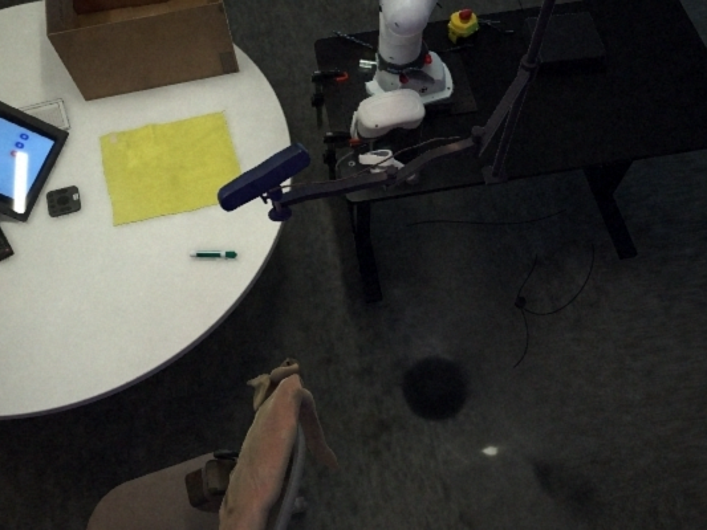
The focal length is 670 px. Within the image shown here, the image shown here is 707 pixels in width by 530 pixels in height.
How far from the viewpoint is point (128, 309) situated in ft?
5.522

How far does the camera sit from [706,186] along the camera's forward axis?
2686mm

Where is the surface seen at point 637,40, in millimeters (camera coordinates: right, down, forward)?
(867, -686, 2028)

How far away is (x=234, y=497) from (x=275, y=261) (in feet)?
4.434

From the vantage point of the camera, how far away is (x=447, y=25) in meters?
1.999

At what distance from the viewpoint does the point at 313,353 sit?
238.4 cm

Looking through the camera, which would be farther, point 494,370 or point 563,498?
point 494,370

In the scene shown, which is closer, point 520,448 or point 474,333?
point 520,448

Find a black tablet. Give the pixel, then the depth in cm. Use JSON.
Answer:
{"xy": [1, 162], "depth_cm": 180.9}

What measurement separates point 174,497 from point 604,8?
1.908m

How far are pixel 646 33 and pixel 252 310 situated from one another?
160.2 centimetres

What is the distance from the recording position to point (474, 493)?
2161 millimetres

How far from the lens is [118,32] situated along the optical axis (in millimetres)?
1803

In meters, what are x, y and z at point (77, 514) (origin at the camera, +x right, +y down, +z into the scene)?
(-0.882, 0.800, 2.148)

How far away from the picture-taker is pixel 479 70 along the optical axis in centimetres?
197.7

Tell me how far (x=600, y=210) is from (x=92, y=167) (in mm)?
1837

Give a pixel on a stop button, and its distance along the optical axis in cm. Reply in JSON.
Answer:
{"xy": [467, 23], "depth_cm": 197.0}

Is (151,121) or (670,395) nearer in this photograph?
(151,121)

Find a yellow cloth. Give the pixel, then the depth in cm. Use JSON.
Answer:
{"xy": [150, 187], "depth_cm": 184.3}

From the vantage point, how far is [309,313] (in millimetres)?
2454
